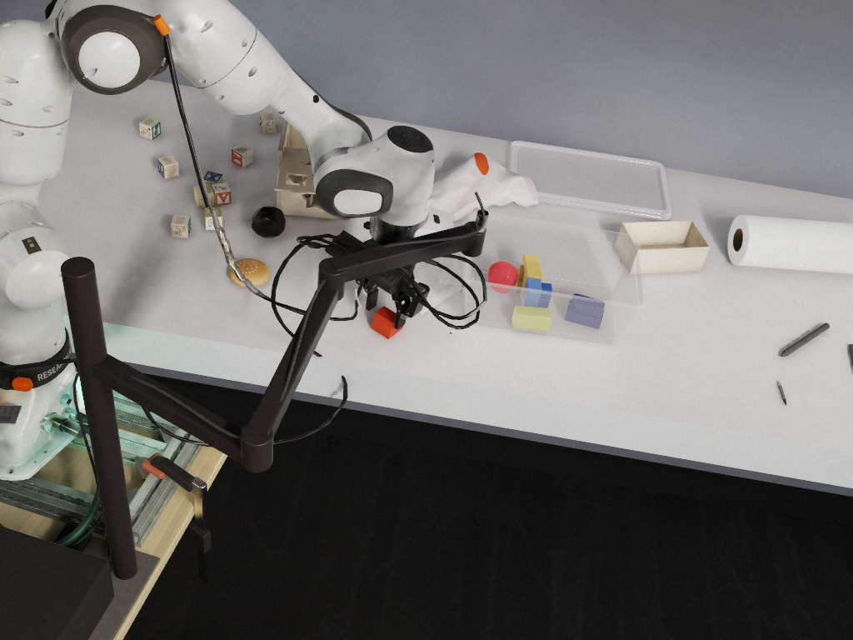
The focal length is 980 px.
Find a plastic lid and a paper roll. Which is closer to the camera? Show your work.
Plastic lid: pixel (646, 192), depth ≈ 206.0 cm
Paper roll: pixel (835, 255), depth ≈ 187.0 cm
Depths: 187.0 < 206.0
Answer: paper roll
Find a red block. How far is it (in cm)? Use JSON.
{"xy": [381, 323], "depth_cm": 164.5}
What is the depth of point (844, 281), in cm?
192.2
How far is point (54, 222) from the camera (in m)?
1.77
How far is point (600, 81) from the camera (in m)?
2.04
